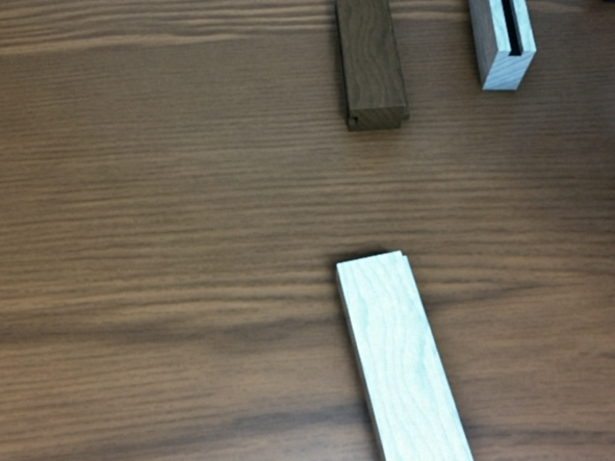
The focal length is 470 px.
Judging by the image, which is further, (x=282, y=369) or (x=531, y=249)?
(x=531, y=249)

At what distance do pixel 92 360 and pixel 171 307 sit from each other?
1.68 inches

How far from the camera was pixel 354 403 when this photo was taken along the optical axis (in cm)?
20.6

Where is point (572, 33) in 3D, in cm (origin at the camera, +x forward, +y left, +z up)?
(29.8, -16.9, 12.5)

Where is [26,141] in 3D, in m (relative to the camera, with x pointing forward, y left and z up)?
(0.278, 0.168, 0.053)

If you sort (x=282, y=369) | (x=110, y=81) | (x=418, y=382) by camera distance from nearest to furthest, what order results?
(x=418, y=382) < (x=282, y=369) < (x=110, y=81)

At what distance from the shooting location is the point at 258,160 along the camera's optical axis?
26.5 centimetres

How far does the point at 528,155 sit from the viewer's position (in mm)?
259

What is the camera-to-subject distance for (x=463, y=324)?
0.219 meters

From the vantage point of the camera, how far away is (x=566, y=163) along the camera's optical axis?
0.256 meters

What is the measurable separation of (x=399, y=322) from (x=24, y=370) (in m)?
0.175

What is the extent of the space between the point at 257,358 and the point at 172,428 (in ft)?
0.154

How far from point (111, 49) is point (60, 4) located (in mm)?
64

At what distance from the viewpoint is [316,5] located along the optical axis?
1.047ft

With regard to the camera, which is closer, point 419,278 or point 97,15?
point 419,278

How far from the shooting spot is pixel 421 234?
9.47 inches

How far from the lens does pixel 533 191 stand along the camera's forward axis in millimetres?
249
